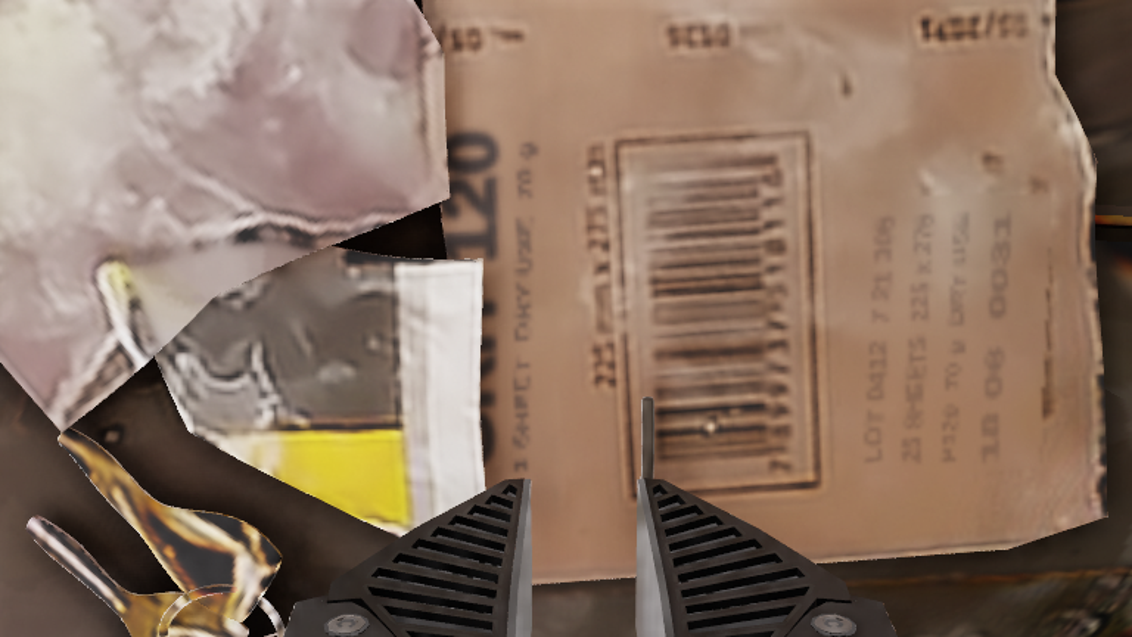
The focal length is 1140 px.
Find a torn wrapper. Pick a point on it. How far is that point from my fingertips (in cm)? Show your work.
Where the fingertips would meet: at (584, 556), depth ~ 19.3 cm
Torn wrapper: at (307, 366), depth ~ 23.3 cm
Ahead = object depth - fingertip depth = 23.3 - 19.3 = 4.0 cm
Right of the fingertips ~ -5.6 cm
Down from the fingertips ~ -3.0 cm
Total distance = sqrt(ahead**2 + right**2 + down**2) = sqrt(4.0**2 + (-5.6)**2 + (-3.0)**2) = 7.5 cm
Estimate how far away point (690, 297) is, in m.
0.235
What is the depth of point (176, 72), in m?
0.219
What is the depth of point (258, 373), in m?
0.234
